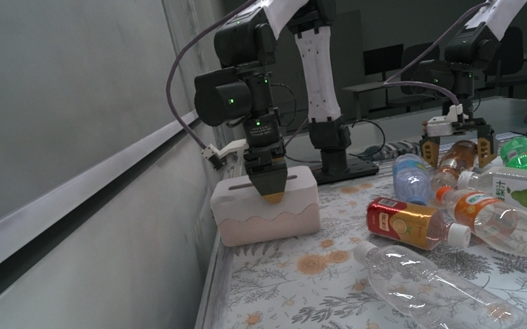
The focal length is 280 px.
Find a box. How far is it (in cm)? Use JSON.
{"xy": [275, 231], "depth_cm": 49.6}
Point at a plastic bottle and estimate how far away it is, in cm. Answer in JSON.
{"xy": [425, 220], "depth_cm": 38.5}
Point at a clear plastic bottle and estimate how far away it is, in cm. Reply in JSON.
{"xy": [466, 206], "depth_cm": 40.6}
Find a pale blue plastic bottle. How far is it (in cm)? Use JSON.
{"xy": [405, 187], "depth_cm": 49.8}
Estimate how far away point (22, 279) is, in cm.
23.0
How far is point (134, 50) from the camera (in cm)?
55.2
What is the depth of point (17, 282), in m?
0.23
